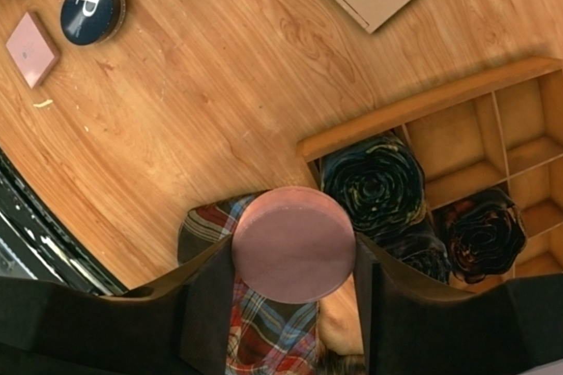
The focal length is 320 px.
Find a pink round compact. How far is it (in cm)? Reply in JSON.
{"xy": [319, 241], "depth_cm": 13.3}
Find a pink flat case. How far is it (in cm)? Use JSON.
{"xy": [40, 59], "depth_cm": 22.9}
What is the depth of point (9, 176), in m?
0.317
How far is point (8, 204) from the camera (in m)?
0.330
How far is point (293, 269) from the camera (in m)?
0.141
